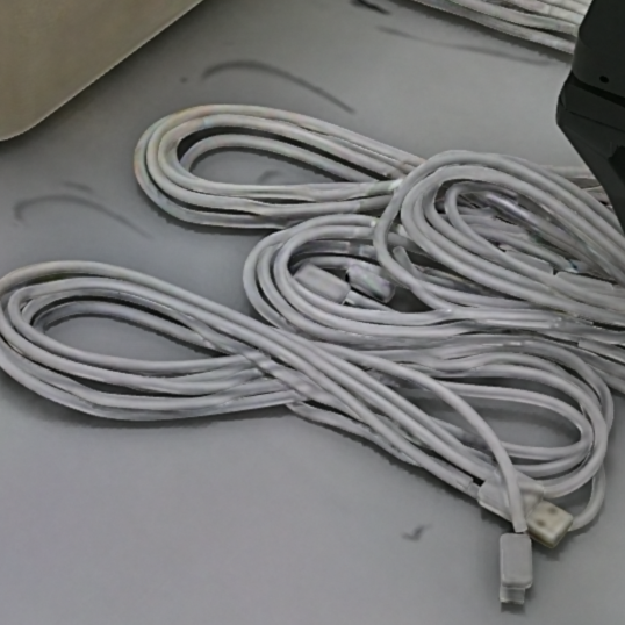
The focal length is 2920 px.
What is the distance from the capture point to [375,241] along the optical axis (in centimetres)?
88.5

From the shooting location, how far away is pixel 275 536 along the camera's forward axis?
2.780ft

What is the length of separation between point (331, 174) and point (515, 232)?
66 mm

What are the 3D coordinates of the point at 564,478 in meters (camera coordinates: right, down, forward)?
(0.074, 0.048, 0.859)

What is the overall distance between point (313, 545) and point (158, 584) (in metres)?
0.046

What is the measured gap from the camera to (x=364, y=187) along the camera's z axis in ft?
2.968

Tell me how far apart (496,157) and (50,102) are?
0.141m

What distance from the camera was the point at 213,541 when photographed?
84.5 centimetres

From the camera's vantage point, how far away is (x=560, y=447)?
2.828 ft

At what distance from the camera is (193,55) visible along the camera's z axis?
949 mm

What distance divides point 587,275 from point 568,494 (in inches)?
3.02

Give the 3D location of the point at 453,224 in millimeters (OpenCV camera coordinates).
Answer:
(43, -26, 882)

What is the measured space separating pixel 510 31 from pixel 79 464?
0.703 ft

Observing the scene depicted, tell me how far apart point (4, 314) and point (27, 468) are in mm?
47

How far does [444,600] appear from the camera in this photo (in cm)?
83.9

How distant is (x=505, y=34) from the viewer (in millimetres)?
963

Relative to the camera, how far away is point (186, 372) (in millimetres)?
867

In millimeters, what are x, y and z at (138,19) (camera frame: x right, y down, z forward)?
(-55, -93, 926)
